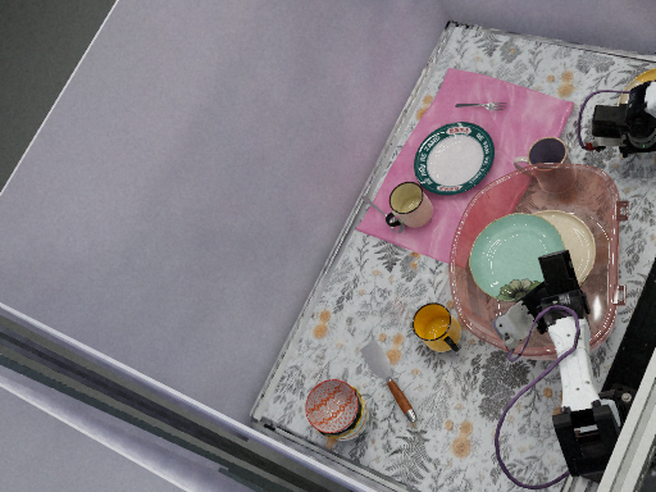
depth reading for point [514, 473] (feet) ... 6.3
distance from camera to point [426, 460] (feet) ... 6.6
distance from camera to the yellow cup near [443, 326] (feet) ... 7.0
camera range to the white plate near [452, 172] (feet) ... 7.5
depth of the metal spatula near [381, 367] (feet) ... 7.0
viewer distance to the cream mug near [409, 209] (feet) ... 7.5
